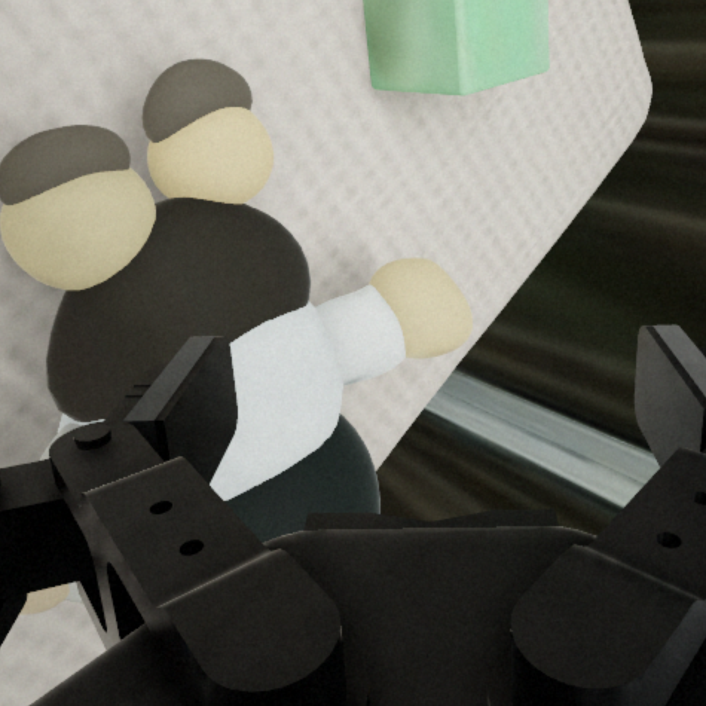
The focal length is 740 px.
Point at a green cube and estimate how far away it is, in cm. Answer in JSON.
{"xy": [454, 40], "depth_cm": 26.4}
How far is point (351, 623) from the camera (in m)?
0.074
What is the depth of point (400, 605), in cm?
7.6
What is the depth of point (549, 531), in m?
0.087
